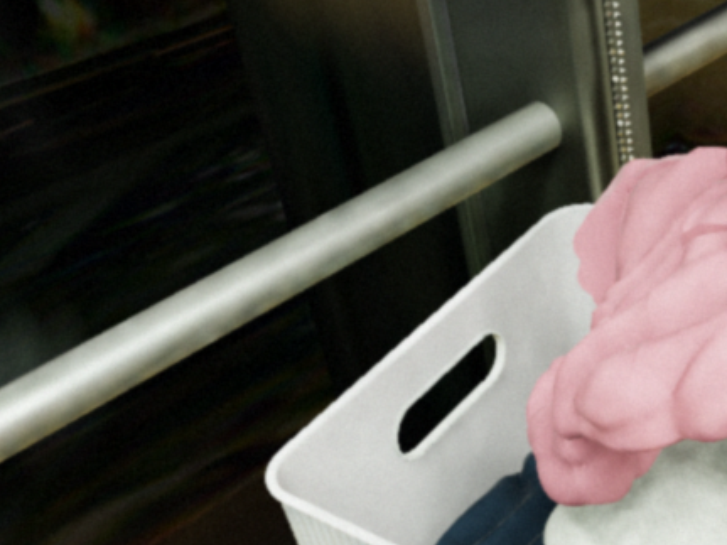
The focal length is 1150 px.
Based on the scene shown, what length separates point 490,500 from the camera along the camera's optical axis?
66.6 centimetres

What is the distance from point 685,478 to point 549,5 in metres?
0.33

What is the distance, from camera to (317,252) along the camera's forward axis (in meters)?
0.71

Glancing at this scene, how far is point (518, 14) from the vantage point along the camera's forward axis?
774 mm

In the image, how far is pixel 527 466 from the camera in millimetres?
690

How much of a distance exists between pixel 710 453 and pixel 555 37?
30.2 centimetres

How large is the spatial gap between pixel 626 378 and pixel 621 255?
0.10m

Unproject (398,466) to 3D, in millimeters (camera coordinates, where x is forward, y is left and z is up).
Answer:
(642, -20, -108)

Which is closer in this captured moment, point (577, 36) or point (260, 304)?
point (260, 304)

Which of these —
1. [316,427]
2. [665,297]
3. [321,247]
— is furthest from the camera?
[321,247]

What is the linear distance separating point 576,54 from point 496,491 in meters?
0.29

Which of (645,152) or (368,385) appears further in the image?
(645,152)

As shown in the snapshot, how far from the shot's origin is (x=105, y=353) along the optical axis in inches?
25.47

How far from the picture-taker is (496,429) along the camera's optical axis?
2.326ft

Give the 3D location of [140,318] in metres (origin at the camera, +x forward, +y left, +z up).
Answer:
(0.664, 0.127, -0.026)

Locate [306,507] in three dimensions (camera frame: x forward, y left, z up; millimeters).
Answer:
(535, 26, -108)

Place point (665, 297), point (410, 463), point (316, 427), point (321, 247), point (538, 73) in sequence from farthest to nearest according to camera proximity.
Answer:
point (538, 73)
point (321, 247)
point (410, 463)
point (316, 427)
point (665, 297)

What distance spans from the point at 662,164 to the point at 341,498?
0.24m

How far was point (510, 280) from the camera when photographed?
0.69m

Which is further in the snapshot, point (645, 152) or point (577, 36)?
point (645, 152)

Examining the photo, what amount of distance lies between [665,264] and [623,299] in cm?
2.6

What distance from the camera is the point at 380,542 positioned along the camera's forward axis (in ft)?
1.66

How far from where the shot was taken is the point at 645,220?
0.53 meters
